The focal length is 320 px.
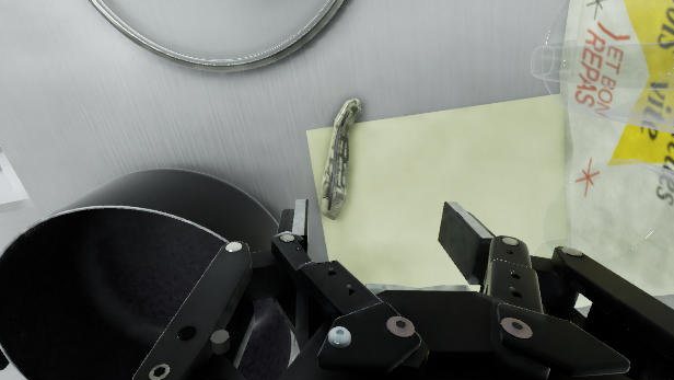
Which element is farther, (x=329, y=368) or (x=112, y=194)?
(x=112, y=194)

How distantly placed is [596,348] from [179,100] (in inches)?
12.06

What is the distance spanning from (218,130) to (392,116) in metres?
0.161

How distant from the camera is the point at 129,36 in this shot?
245 millimetres

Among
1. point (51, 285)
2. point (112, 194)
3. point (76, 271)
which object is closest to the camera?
point (112, 194)

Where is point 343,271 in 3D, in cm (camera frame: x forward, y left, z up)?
(9.2, -0.1, -2.3)

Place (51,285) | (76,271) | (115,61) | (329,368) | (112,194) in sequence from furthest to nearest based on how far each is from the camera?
1. (76,271)
2. (51,285)
3. (115,61)
4. (112,194)
5. (329,368)

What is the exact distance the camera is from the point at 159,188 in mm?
237

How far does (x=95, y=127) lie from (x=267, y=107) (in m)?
0.161

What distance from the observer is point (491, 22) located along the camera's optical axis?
27.4 cm

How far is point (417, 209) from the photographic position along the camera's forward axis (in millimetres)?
335

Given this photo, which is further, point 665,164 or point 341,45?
point 665,164

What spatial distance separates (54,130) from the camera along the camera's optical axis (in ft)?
0.920

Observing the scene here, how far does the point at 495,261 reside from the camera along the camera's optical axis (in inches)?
4.06

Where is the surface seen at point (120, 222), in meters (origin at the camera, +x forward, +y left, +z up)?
(0.318, 0.224, -0.034)

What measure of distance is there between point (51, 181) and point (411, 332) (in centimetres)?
37.8

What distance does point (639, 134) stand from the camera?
314 millimetres

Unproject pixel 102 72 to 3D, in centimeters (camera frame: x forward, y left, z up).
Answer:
(26.5, 20.5, 10.2)

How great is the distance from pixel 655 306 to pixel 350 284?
0.271 feet

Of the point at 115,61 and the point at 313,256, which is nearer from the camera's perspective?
the point at 115,61

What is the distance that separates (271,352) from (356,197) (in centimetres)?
18.0

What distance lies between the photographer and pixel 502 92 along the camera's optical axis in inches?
11.70

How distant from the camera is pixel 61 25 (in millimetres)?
248
